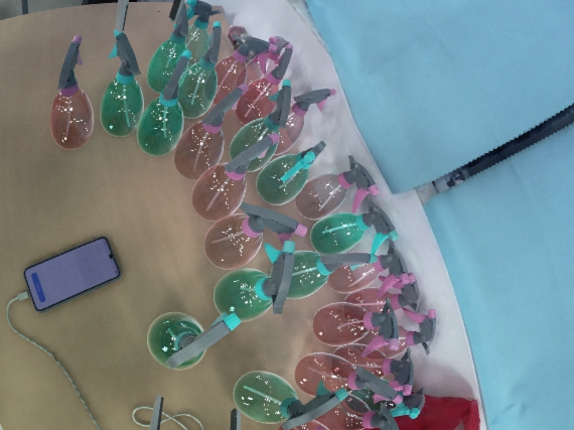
### Give me the range from the camera to the green spray bottle at (x=163, y=139). [cm] A rough figure will do.
approximately 45 cm

### Give me the range from the camera to pixel (x=288, y=209). [cm] A rough figure will do.
approximately 62 cm

### Give me the range from the camera to the phone at (x=66, y=285). [cm] A rough figure will do.
approximately 34 cm

### Give me the range from the camera to pixel (x=84, y=155). [cm] A rough figure will do.
approximately 42 cm

### Give me the range from the camera to pixel (x=542, y=240). [cm] A rough figure will do.
approximately 34 cm

### Give me the range from the camera to pixel (x=454, y=265). [cm] A rough figure will do.
approximately 45 cm

### The green spray bottle at (x=163, y=139) from the phone at (x=66, y=285), distance (cm)? A rough figure will do.
approximately 29 cm

